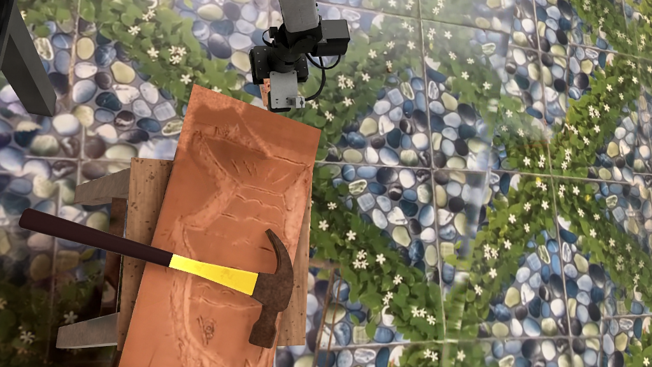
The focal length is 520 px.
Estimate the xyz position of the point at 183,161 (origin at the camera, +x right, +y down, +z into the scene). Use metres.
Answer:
(-0.172, -0.027, 0.627)

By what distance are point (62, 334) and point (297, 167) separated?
54.2 cm

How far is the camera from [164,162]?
0.639 m

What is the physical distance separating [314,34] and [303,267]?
1.272ft

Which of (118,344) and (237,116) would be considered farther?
(237,116)

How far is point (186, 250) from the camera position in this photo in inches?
24.01

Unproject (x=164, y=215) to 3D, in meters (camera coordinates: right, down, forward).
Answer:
(-0.189, 0.038, 0.607)

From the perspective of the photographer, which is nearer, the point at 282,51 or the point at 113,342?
the point at 113,342

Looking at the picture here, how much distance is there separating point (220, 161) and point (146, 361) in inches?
9.61

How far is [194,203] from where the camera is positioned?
62.1 centimetres

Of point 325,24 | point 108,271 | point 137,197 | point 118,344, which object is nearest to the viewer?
point 118,344

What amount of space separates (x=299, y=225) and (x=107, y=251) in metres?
0.286

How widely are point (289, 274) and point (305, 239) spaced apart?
7.4 centimetres

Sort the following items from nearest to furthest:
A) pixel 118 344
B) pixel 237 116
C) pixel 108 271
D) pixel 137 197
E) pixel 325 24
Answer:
pixel 118 344
pixel 137 197
pixel 237 116
pixel 108 271
pixel 325 24

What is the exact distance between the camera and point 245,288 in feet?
1.971

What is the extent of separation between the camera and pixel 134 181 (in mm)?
623

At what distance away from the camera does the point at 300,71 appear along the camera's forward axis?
1008 millimetres

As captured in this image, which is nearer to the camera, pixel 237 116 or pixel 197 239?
pixel 197 239

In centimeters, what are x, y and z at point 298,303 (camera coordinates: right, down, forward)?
(-3.5, 15.3, 65.9)

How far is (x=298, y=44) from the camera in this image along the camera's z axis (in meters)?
0.850

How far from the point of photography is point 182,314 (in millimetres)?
595

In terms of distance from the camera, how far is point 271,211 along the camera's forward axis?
0.651 meters

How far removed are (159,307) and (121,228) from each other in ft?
0.661
